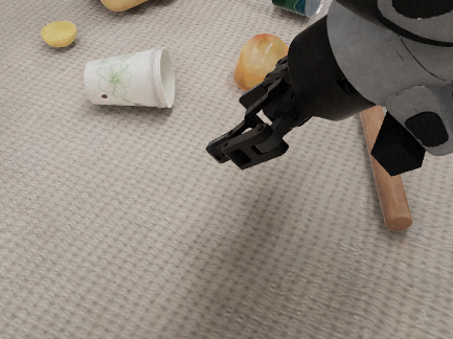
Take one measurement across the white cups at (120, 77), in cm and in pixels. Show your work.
Actual size ≈ 5.8 cm
Opposite edges: (118, 55), (124, 105)
Size in the image = √((124 − 118)² + (105 − 55)²) = 50 px
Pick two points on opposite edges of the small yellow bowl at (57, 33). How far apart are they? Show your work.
Actual size ≈ 5.3 cm
Opposite edges: (40, 33), (76, 33)
Size in the image = 76 − 40 = 36 px
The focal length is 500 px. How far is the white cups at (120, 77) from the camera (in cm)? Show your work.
Depth = focal length × actual size ÷ size in the image = 500 × 5.8 ÷ 50 = 58.0 cm
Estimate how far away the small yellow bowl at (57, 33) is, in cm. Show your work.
Depth = focal length × actual size ÷ size in the image = 500 × 5.3 ÷ 36 = 73.6 cm
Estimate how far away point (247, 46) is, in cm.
62.0
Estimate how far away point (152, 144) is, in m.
0.57
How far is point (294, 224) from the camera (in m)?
0.50
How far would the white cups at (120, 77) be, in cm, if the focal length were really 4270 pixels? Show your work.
Depth = focal length × actual size ÷ size in the image = 4270 × 5.8 ÷ 50 = 495.3 cm
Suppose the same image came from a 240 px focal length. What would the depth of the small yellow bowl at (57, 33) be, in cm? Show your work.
Depth = focal length × actual size ÷ size in the image = 240 × 5.3 ÷ 36 = 35.3 cm
